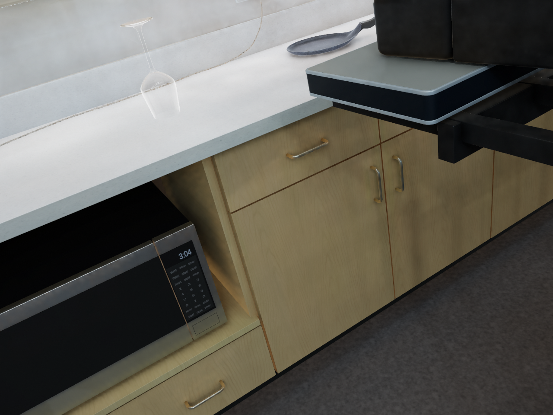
distance from camera to the drawer @ (249, 365)? Round it. Say it as you would aloud.
four feet
What's the depth of the door @ (338, 209) in this frame? Round it. Say it as you would aloud.
four feet
Is the spot at pixel (270, 150) more in the foreground than the spot at pixel (488, 319)? Reply YES or NO.
YES
